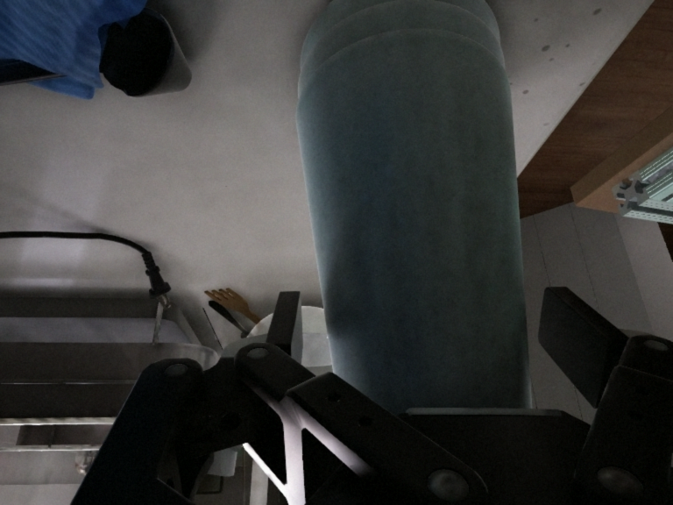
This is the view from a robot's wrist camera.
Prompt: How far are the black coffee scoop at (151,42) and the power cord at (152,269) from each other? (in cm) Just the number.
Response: 21.7

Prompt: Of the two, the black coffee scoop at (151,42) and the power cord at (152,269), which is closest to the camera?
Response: black coffee scoop

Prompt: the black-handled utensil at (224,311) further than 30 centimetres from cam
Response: Yes

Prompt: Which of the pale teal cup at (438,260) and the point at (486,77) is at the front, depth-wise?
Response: pale teal cup at (438,260)

